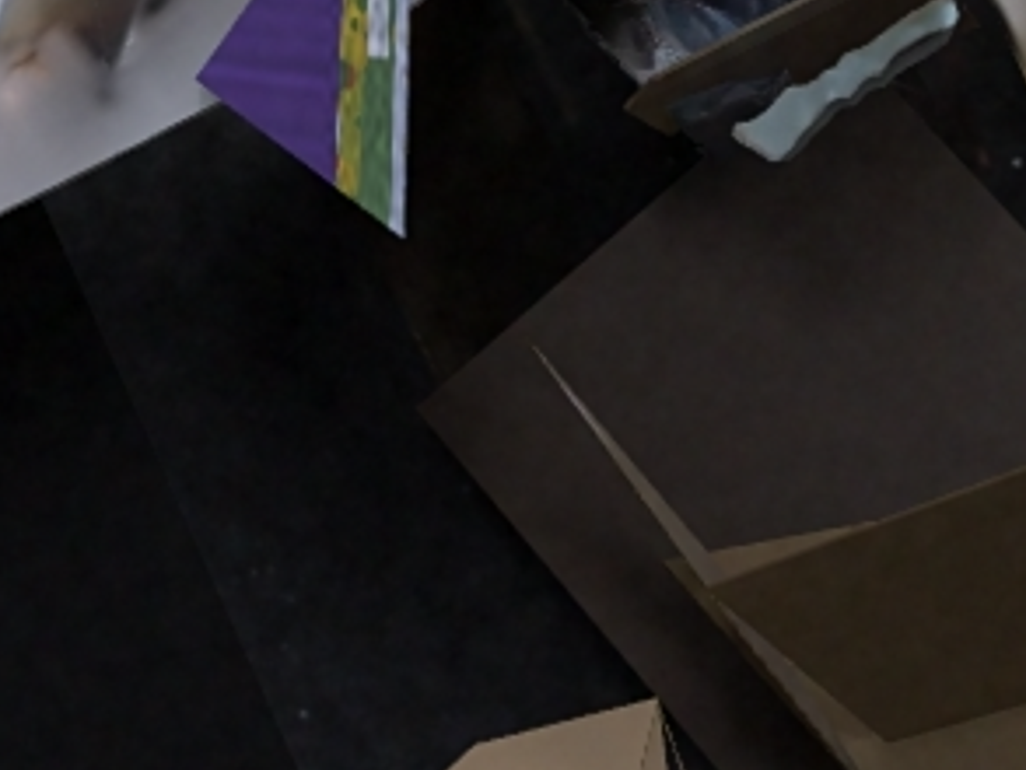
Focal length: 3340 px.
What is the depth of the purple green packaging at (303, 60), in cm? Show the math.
Physical span ≈ 13.2 cm
Edges: (210, 58), (409, 63)
Span in the image = √((409 - 210)² + (63 - 58)²) = 199 px
Distance from the camera = focal length · physical span / span in the image = 3340 · 13.2 / 199 = 221.5 cm
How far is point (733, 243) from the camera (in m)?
2.79
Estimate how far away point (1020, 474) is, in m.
2.29
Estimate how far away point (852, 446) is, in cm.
274.0
